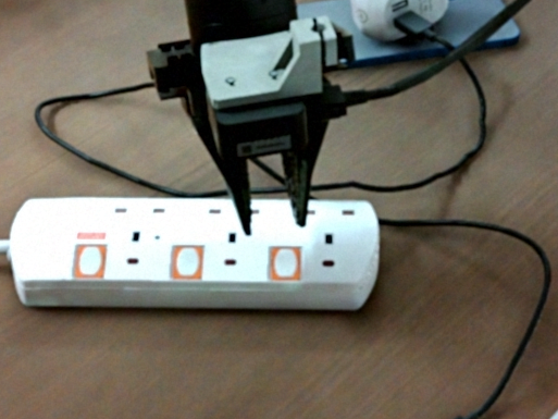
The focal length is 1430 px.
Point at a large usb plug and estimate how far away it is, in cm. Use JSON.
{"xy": [426, 29], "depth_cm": 94.0}
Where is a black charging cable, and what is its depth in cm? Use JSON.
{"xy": [492, 402], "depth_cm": 73.7}
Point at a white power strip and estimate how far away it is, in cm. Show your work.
Location: (174, 266)
Endpoints: (8, 251), (378, 255)
Size in pixels = sqrt((378 - 8)^2 + (255 - 251)^2) = 370 px
Physical size: about 20.7 cm
Distance from the camera = focal length * physical size / size in pixels = 1430 * 20.7 / 370 = 80.0 cm
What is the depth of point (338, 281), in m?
0.785
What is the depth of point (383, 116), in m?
0.934
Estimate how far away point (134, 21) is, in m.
1.023
